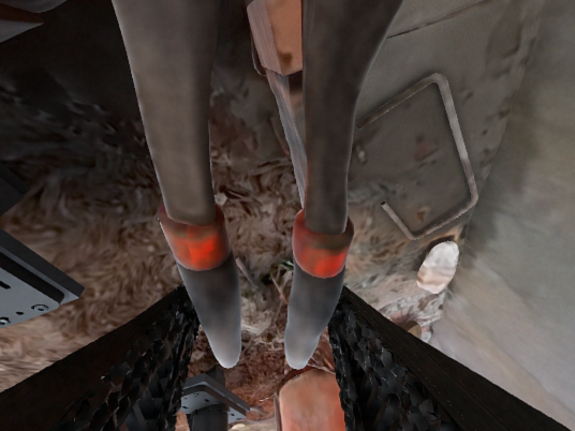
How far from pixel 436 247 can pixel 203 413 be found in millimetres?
454

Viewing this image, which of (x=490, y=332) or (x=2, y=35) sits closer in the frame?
(x=2, y=35)

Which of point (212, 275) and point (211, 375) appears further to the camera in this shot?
point (211, 375)

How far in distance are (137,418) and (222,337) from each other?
4.2cm

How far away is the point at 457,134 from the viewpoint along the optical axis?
0.20 metres

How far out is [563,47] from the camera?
0.536 ft

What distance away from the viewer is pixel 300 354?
11.6cm

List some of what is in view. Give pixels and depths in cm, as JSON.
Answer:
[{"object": "pliers", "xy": [162, 26], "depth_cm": 2.7}, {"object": "loose steel stirrup", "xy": [457, 133], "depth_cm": 19.6}]

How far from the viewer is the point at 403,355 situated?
53 mm

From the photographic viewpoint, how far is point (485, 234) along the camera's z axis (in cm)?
26.5

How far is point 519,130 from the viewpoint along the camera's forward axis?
20.4 centimetres

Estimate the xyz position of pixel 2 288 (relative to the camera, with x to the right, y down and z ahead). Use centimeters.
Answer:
(-22.9, 5.9, 17.2)

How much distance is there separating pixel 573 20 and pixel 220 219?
9.32 inches

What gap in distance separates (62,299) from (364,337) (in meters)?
0.27

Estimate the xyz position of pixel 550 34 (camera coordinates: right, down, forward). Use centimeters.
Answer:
(16.5, -11.4, 16.7)

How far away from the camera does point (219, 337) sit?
96 millimetres

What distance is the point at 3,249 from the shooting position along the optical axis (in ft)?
0.54

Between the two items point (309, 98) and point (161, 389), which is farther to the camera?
point (161, 389)
